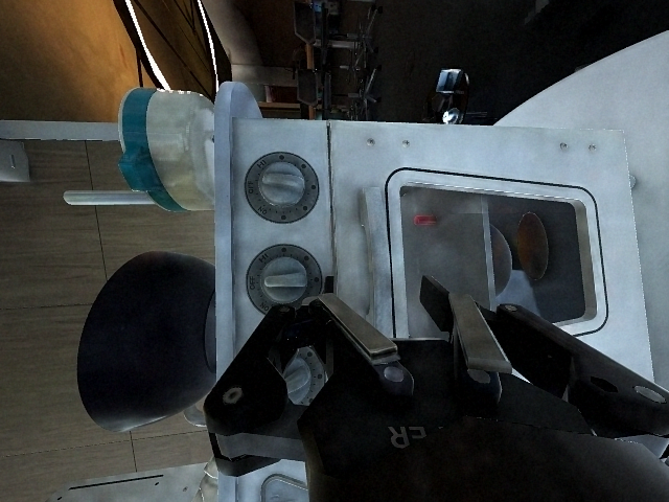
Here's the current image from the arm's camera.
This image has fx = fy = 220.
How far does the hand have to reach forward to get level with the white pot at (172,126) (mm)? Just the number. 58
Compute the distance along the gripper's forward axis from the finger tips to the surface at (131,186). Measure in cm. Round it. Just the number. 4
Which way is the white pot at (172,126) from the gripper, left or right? left
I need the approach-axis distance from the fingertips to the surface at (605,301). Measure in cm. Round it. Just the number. 3
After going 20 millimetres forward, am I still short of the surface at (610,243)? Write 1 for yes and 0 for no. 1
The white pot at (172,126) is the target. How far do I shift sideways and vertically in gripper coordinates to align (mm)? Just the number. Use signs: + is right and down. (-174, -123)
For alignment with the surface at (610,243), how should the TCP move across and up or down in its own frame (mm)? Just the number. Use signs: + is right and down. (230, -21)
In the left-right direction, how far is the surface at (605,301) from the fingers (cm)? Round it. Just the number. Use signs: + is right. 22
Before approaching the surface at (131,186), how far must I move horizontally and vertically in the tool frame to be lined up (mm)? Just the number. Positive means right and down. (-206, -72)
